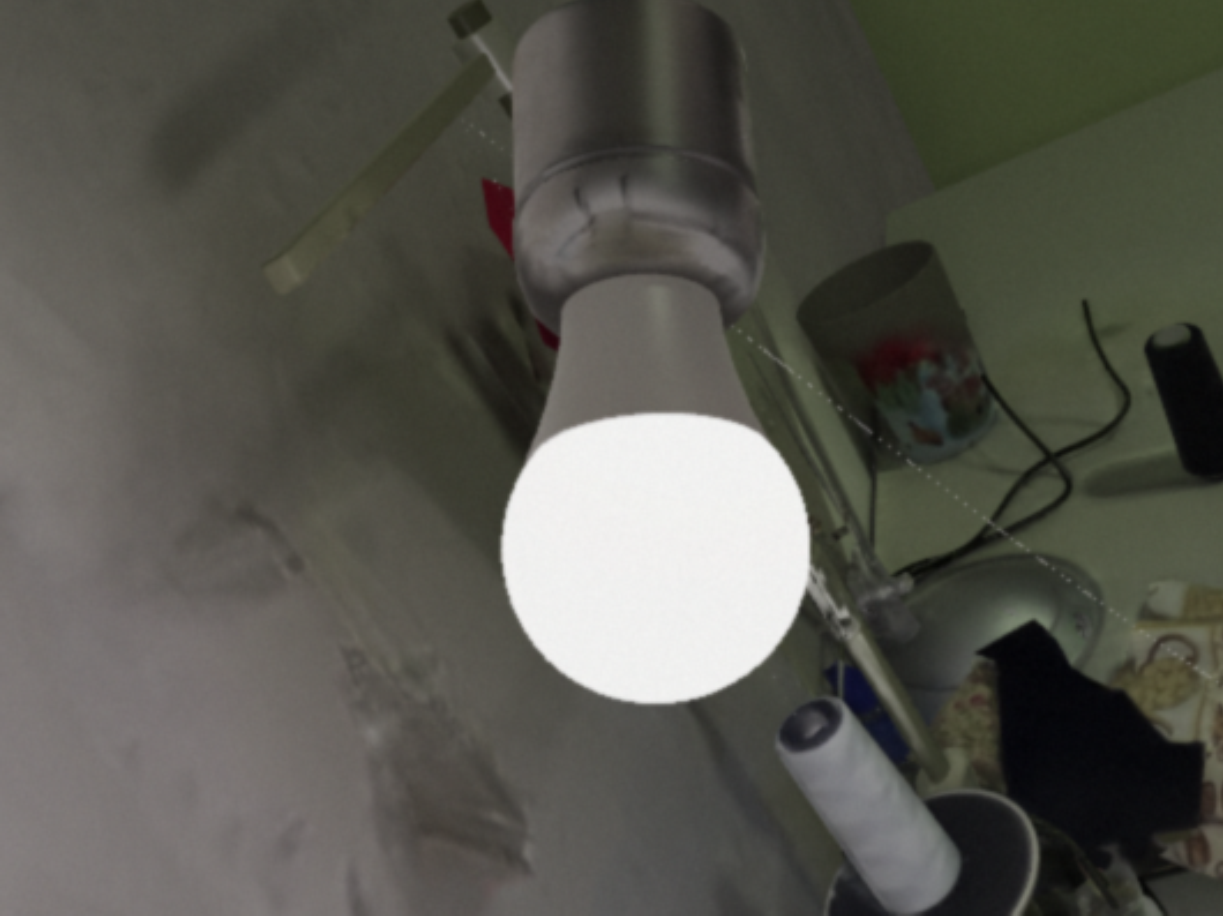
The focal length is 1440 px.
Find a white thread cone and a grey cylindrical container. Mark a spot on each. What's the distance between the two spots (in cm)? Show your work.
White thread cone: pixel (852, 778), depth ~ 69.6 cm
Grey cylindrical container: pixel (905, 400), depth ~ 133.0 cm
Gap in the image plane ~ 22.9 cm
Depth gap = 133.0 - 69.6 = 63.4 cm
Straight-line distance = sqrt(gap in the image plane**2 + depth gap**2) = sqrt(22.9**2 + 63.4**2) = 67.4 cm
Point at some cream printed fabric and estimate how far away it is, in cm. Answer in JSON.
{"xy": [1210, 624], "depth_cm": 95.5}
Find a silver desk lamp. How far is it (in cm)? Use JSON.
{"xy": [612, 531], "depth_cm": 25.6}
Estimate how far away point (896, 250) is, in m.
1.40
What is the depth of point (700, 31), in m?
0.31
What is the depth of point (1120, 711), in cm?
91.8
